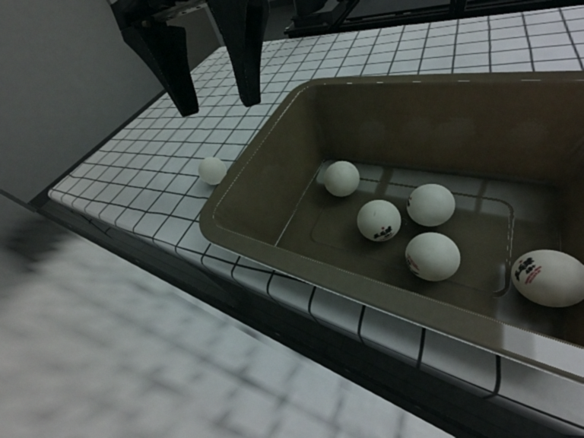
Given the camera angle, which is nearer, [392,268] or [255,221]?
[392,268]

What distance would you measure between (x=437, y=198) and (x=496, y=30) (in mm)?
422

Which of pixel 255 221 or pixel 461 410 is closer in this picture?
pixel 255 221

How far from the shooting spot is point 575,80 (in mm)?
191

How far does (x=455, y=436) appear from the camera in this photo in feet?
2.235

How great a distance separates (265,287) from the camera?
0.849 ft

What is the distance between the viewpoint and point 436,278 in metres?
0.195

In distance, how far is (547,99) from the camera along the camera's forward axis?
0.204 meters

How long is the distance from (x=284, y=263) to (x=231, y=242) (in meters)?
0.047

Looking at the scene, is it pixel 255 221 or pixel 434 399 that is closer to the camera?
pixel 255 221

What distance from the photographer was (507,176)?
25.3 centimetres

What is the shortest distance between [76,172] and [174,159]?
0.245 m

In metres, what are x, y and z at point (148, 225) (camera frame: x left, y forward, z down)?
(0.206, 0.360, 0.009)

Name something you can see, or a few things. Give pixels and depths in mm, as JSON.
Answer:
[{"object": "white table tennis ball", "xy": [369, 217], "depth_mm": 225}]

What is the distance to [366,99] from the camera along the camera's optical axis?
27.2 cm

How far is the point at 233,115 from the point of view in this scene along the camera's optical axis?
1.601 ft

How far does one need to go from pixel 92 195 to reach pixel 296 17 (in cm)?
60.7

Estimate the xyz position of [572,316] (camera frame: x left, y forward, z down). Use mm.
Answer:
(-193, 173, 67)
